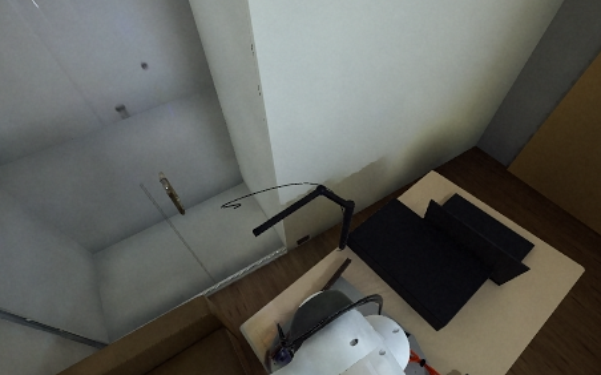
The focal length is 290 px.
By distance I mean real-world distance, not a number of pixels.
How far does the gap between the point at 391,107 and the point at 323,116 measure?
1.542 ft

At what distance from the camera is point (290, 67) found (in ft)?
3.610

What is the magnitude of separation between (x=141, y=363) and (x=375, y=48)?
1702 mm

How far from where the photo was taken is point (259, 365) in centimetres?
175.2

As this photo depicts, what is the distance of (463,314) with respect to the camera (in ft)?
3.693

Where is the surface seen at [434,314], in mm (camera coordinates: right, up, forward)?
(460, -442, 1044)

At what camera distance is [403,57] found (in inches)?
55.70

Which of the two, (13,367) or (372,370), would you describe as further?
(13,367)

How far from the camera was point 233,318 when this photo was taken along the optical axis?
6.291 ft

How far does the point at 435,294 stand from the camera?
1086mm

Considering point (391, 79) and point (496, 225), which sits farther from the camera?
point (391, 79)

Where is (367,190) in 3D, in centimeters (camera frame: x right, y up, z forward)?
(48.9, -2.7, 221.3)

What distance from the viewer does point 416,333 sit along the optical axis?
1088 millimetres

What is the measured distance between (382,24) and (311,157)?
659 mm

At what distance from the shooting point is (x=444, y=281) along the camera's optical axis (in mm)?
1115

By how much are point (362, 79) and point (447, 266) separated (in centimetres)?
86.4

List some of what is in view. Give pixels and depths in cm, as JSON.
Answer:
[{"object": "black angled slab", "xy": [497, 251], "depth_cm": 103.4}]
